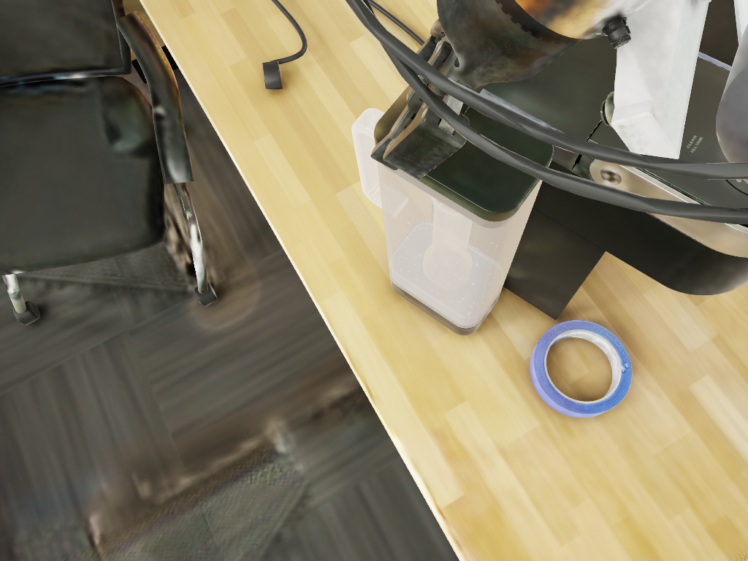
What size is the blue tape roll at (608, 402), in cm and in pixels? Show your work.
Real size: about 10.3 cm
Edges: (544, 333), (616, 404)
Size in the image = sqrt((616 - 544)^2 + (404 - 333)^2) = 101 px
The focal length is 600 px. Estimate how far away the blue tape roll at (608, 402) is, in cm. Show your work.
Depth = focal length * real size / size in the image = 600 * 10.3 / 101 = 61.2 cm
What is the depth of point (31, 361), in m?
1.501
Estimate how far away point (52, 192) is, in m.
1.116
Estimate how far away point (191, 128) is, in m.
1.730
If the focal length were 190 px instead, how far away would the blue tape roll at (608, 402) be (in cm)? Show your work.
Depth = focal length * real size / size in the image = 190 * 10.3 / 101 = 19.4 cm
